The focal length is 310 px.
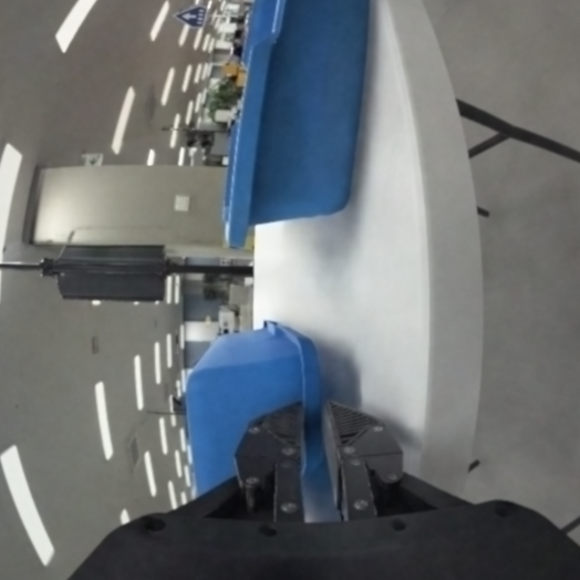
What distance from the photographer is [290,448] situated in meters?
0.104

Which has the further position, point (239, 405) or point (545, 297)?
point (545, 297)

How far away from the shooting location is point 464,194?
0.416 ft

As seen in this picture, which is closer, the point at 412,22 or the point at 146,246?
the point at 412,22

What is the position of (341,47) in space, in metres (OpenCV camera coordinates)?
(0.030, -0.150, 0.145)

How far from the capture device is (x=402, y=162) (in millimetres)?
134

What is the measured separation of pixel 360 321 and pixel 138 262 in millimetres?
1747

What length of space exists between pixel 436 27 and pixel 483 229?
3.313 ft

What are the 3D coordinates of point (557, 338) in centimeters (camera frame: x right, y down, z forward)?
(71.6, 14.3, 59.3)

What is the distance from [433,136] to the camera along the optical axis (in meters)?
0.124

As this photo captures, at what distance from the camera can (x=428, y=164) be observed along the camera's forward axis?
12.2cm

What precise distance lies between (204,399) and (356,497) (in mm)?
122

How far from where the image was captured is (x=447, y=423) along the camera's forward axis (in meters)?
0.119

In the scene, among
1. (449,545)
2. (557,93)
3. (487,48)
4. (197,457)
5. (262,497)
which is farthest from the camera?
(487,48)

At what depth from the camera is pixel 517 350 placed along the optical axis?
731 mm

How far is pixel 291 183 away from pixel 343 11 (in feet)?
0.409

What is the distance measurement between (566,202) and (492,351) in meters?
0.525

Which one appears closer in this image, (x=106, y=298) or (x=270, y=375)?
(x=270, y=375)

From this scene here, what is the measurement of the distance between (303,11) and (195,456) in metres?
0.284

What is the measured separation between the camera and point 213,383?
0.173 meters

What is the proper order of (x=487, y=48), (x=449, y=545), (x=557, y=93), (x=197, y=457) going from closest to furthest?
(x=449, y=545) → (x=197, y=457) → (x=557, y=93) → (x=487, y=48)

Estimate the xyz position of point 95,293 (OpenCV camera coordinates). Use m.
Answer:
(-1.190, 0.038, 1.615)

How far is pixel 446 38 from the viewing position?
876 millimetres
